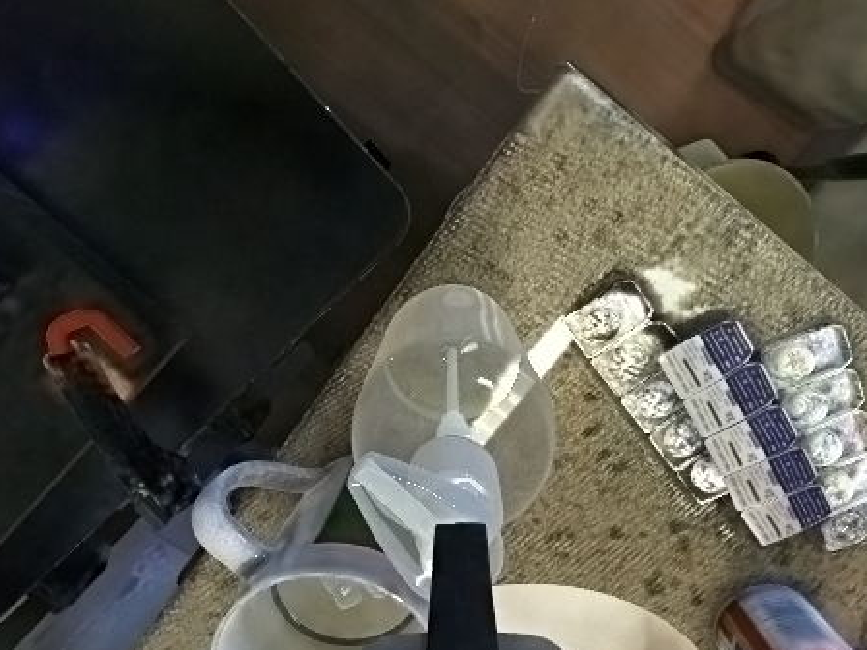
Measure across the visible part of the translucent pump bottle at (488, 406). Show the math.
True size ≈ 6.6 cm
Endpoints: (375, 359), (555, 435)
Size in the image = √((555 - 375)² + (435 - 359)²) = 195 px
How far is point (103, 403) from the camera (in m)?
0.239
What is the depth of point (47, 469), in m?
0.276
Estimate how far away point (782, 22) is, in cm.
81.7
